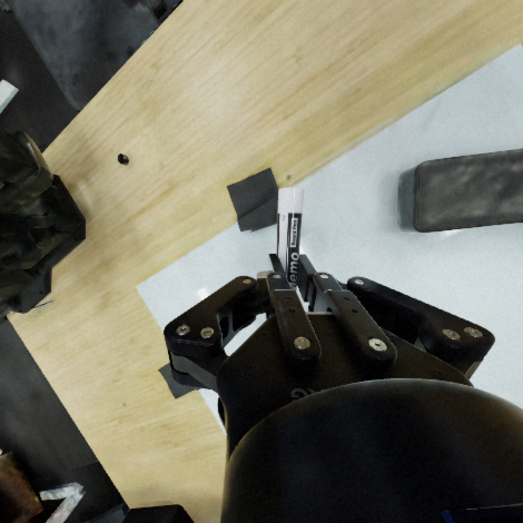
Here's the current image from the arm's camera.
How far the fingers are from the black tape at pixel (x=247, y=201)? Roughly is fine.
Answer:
Something like 8 cm.
